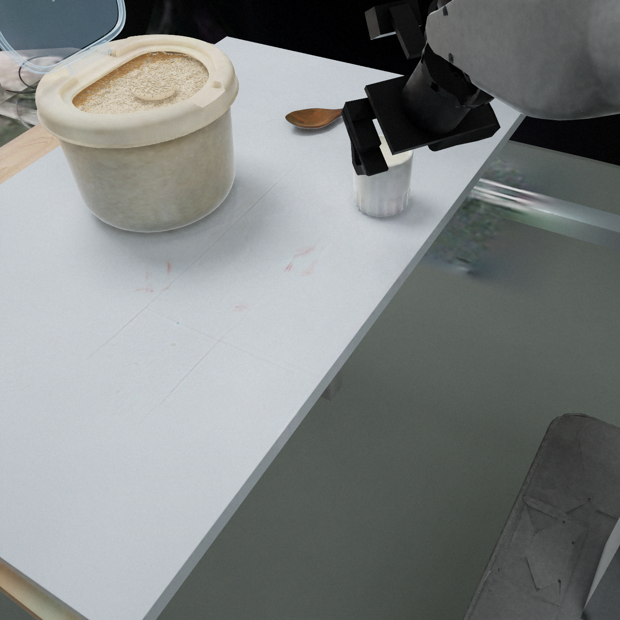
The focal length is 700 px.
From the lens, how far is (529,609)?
2.854 feet

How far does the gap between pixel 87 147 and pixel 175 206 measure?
10.4 centimetres

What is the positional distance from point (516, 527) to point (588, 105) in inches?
28.33

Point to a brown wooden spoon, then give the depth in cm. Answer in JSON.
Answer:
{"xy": [327, 116], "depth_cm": 90.8}

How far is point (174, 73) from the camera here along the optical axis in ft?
2.420

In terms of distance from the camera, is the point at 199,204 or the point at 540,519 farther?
the point at 540,519

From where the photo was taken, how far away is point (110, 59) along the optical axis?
74.4 centimetres

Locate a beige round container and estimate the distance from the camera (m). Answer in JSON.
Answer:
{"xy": [194, 172], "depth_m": 0.706}

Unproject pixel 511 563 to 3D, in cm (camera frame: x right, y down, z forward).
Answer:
(26.4, 33.2, 91.3)

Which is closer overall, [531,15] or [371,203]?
[531,15]

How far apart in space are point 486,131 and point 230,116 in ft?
0.880

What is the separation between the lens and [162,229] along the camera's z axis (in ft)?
2.444

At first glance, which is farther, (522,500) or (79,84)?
(522,500)

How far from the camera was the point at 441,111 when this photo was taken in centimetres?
56.4

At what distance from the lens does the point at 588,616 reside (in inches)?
33.64

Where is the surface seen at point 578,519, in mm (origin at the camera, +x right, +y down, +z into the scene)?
(367, 287, 952)

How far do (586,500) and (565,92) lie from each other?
29.57 inches

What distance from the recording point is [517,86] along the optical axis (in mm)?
411

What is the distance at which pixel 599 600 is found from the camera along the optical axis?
2.679ft
